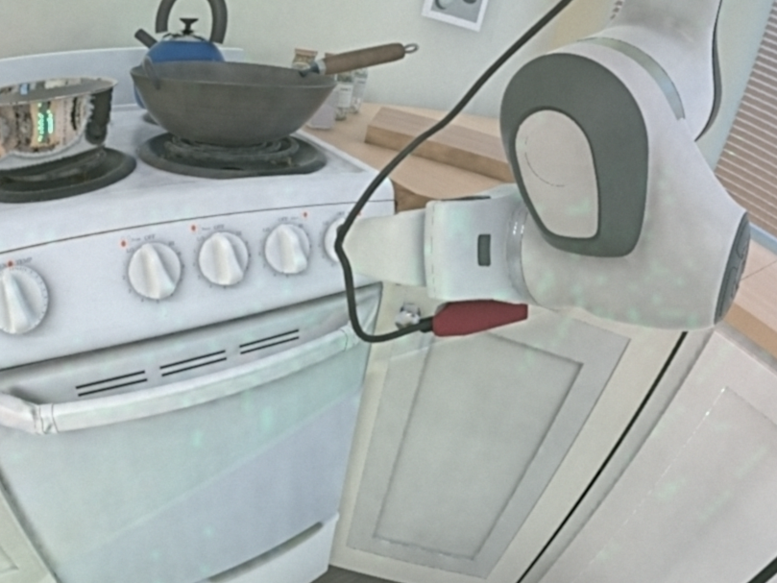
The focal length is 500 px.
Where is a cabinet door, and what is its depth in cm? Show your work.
Location: (449, 418)
Opposite edges: (377, 409), (563, 456)
Apparent size = sqrt((563 - 377)**2 + (456 - 409)**2) = 192 px
Actual size ~ 32.7 cm
Distance = focal length * actual size / apparent size = 500 * 32.7 / 192 = 85.2 cm
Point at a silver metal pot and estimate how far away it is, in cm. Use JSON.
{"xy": [78, 126], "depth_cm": 36.5}
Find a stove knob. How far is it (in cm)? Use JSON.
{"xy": [147, 278], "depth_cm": 39.7}
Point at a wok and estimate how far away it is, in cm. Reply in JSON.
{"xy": [194, 97], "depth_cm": 43.6}
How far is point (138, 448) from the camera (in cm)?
47.9
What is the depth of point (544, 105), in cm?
21.3
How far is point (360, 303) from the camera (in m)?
0.604
